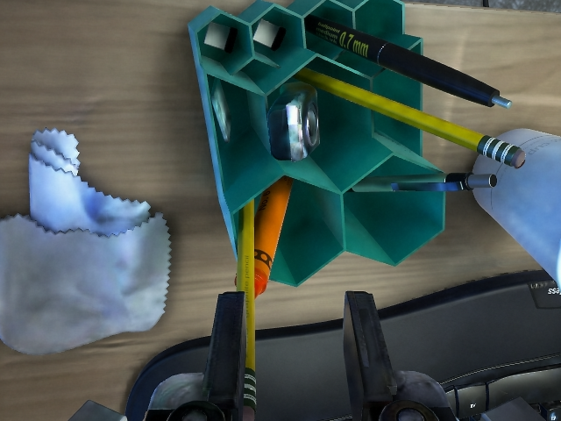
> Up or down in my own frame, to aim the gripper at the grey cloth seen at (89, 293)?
Down.
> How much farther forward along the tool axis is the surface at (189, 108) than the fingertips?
17.3 centimeters.
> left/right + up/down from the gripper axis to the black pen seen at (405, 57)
4.9 centimeters to the right / 4.3 centimeters up.
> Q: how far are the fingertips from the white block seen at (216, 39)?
18.2 centimeters.
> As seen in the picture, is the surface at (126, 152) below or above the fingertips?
Above.
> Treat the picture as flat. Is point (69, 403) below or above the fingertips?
Below.
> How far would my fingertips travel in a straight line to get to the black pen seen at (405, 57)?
13.3 centimeters.
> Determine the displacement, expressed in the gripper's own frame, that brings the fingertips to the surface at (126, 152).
9.2 centimeters to the left / 2.2 centimeters down / 16.3 centimeters forward.
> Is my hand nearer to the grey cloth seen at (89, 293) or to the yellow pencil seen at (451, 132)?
The yellow pencil.
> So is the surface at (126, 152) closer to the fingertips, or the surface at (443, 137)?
The surface at (443, 137).
